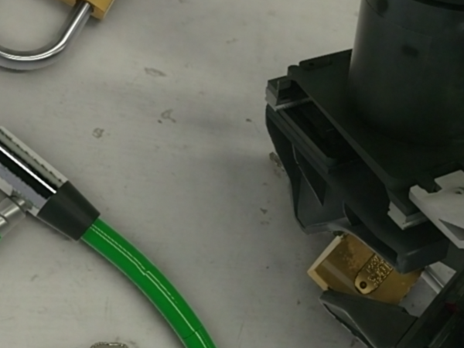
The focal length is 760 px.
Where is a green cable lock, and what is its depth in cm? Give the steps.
Location: (71, 212)
Edge pixels: (22, 200), (50, 165)
Apparent size = √((50 − 22)² + (200 − 165)²) = 45 px
Real size ≈ 2.0 cm
Distance from the camera = focal length × real size / apparent size = 760 × 2.0 / 45 = 33.8 cm
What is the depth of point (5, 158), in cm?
34.2
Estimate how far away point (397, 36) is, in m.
0.256
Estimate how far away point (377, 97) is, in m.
0.275
